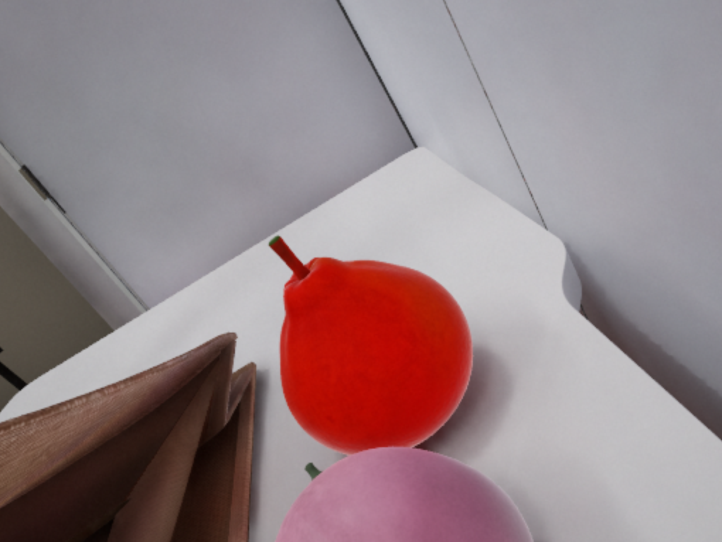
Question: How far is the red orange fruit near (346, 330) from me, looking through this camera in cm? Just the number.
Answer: 20.2

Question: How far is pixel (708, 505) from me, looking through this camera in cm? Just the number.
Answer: 14.5

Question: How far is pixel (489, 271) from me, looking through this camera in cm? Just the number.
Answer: 32.0

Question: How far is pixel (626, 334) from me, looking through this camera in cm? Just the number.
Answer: 28.7

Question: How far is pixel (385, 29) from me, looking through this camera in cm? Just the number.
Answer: 45.6

